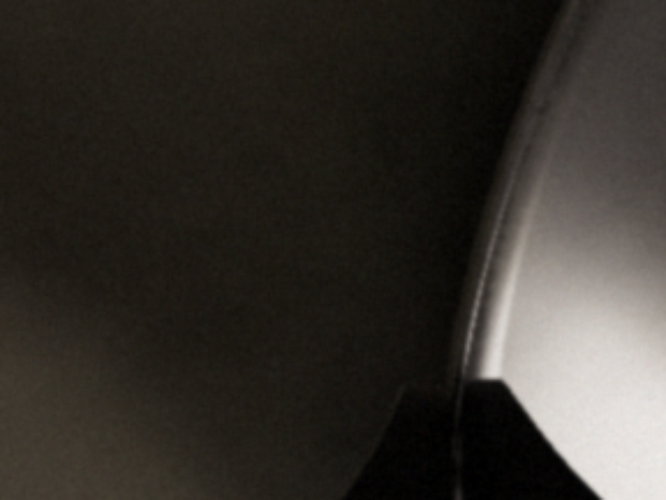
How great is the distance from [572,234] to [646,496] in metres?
0.067

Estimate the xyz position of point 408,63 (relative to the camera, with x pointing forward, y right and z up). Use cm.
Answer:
(12.9, 1.2, 2.8)

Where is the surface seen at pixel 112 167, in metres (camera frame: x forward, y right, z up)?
(0.116, -0.028, 0.010)

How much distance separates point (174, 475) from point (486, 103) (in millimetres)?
79

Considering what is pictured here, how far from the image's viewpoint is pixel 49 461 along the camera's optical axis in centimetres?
12.5

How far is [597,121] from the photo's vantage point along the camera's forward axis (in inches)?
4.71

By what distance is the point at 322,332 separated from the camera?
5.43 inches

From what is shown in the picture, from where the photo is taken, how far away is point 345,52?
124mm

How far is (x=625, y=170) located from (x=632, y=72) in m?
0.015

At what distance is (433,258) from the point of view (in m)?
0.143

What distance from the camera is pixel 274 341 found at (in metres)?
0.134

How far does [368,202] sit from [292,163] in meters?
0.015

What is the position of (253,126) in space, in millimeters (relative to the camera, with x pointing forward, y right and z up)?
(122, -10, 17)

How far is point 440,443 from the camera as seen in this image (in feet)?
0.325

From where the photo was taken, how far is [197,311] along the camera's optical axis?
127 millimetres

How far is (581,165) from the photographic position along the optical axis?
0.121 m
